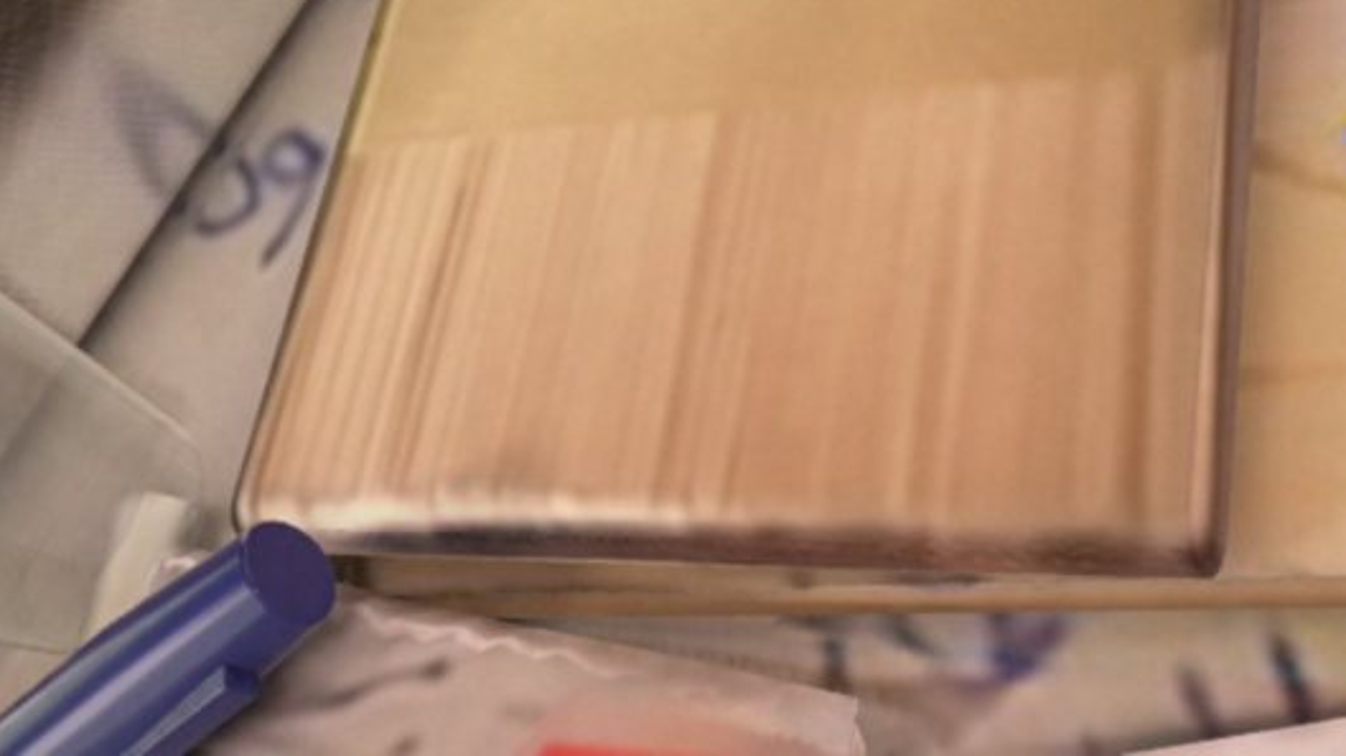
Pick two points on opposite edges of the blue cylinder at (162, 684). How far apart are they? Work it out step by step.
Physical size ~ 1.5 cm
Edge pixels: (113, 621), (203, 737)
Size in pixels = sqrt((203 - 113)**2 + (737 - 621)**2) = 147 px
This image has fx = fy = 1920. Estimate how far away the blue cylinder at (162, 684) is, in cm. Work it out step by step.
Distance = focal length * physical size / size in pixels = 1920 * 1.5 / 147 = 19.6 cm
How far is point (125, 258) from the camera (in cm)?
26.3
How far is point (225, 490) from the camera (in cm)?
23.8
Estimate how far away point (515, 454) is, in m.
0.191
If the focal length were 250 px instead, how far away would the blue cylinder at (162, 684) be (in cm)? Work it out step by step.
Distance = focal length * physical size / size in pixels = 250 * 1.5 / 147 = 2.6 cm
